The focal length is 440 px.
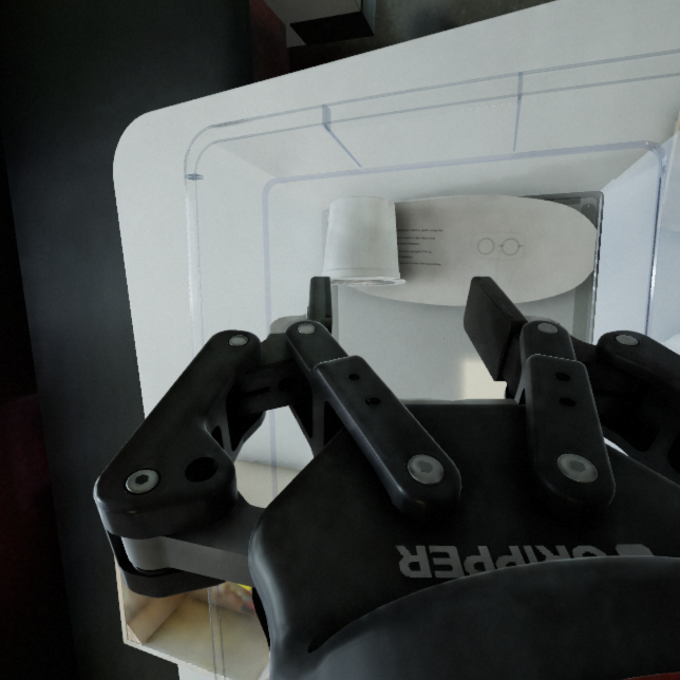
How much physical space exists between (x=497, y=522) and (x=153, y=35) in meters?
0.743

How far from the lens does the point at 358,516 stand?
74 mm

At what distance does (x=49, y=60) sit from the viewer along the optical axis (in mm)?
657

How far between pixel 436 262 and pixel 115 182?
0.260 m

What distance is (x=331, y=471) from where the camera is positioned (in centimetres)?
8.2

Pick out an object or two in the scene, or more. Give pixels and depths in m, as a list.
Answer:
- white container (354, 223): 0.236 m

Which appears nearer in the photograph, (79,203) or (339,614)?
(339,614)

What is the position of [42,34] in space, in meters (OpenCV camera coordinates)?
(-0.459, -0.472, 0.653)

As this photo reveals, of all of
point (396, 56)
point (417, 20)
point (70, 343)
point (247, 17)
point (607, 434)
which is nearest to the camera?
point (607, 434)

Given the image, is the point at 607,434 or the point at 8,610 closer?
the point at 607,434

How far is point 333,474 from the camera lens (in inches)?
3.22

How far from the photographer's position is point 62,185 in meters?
0.690

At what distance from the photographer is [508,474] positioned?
8.4cm

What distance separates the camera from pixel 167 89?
60.0 cm

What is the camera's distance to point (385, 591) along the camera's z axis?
64 millimetres

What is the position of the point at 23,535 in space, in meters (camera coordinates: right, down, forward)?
(-0.582, 0.360, 0.791)

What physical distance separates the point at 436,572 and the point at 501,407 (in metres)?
0.044

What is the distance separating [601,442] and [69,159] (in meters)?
0.821
